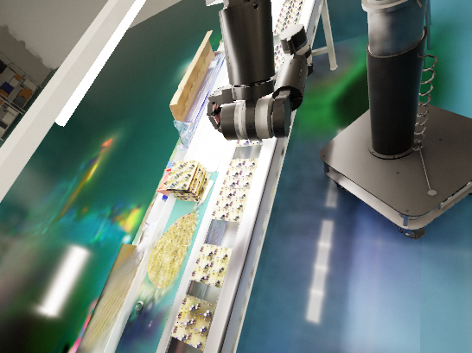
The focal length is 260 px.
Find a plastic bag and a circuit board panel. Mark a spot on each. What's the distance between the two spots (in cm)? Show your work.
Plastic bag: at (184, 133), depth ≈ 145.5 cm
Circuit board panel: at (221, 209), depth ≈ 111.2 cm
Difference in the image plane ≈ 44.7 cm
Depth difference = 145.5 - 111.2 = 34.3 cm
Distance = sqrt(difference in the image plane^2 + depth difference^2) = sqrt(44.7^2 + 34.3^2) = 56.3 cm
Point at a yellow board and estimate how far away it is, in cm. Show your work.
Location: (202, 272)
Edges: (205, 283), (216, 245)
Size in pixels = sqrt((216 - 205)^2 + (283 - 245)^2) = 40 px
Physical size ≈ 15.2 cm
Distance from the camera = focal length * physical size / size in pixels = 260 * 15.2 / 40 = 98.8 cm
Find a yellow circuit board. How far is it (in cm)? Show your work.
Location: (246, 170)
Edges: (235, 187), (244, 158)
Size in pixels = sqrt((244 - 235)^2 + (187 - 158)^2) = 30 px
Physical size ≈ 13.9 cm
Distance from the camera = focal length * physical size / size in pixels = 260 * 13.9 / 30 = 120.5 cm
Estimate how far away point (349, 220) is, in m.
1.620
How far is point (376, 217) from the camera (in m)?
1.550
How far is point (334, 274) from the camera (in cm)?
151.8
